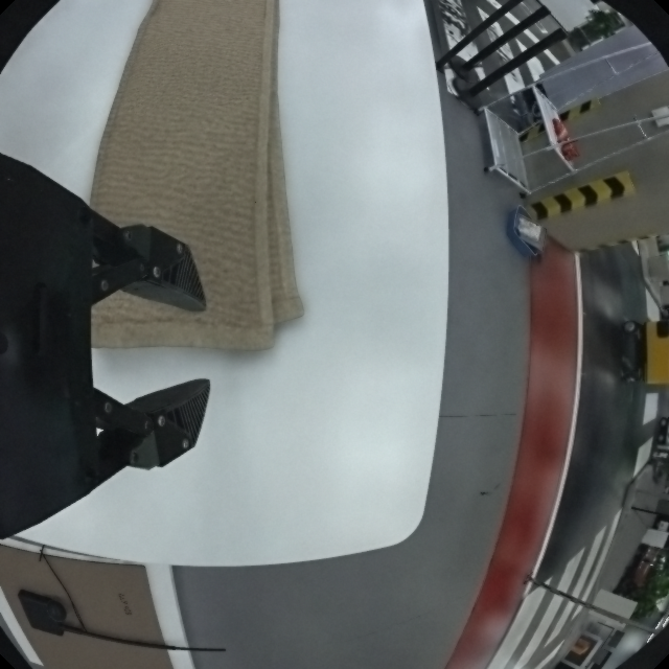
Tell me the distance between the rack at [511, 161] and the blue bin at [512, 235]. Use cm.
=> 44.2cm
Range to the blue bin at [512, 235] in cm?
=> 160.3cm
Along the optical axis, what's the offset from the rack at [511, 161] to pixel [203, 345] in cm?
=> -121.7cm
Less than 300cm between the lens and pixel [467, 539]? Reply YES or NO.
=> YES
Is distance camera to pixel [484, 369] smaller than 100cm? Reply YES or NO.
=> NO
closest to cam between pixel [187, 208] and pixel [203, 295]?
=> Pixel [203, 295]
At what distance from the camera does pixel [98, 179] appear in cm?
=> 18.9cm
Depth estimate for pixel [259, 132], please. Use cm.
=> 24.1cm
